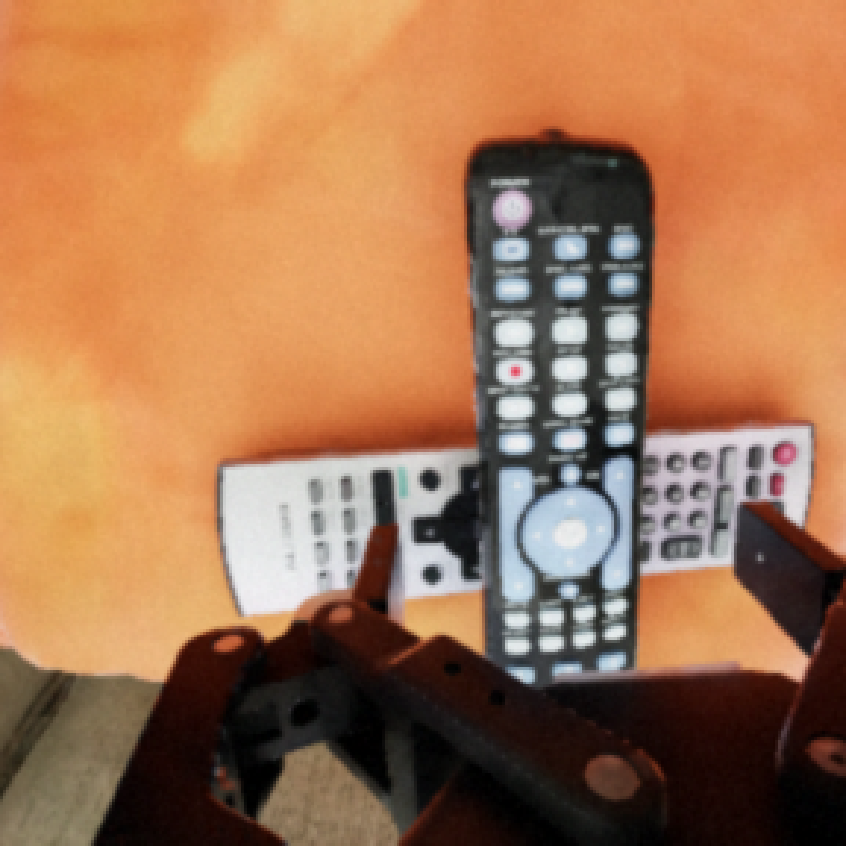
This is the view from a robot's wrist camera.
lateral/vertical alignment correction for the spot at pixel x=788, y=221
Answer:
Right by 77 millimeters / up by 81 millimeters.
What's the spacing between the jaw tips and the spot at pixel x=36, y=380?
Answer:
164 millimeters.
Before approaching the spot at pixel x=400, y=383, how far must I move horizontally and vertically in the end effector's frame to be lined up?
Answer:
Left by 45 millimeters / up by 31 millimeters.
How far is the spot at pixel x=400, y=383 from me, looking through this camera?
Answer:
200 millimeters.
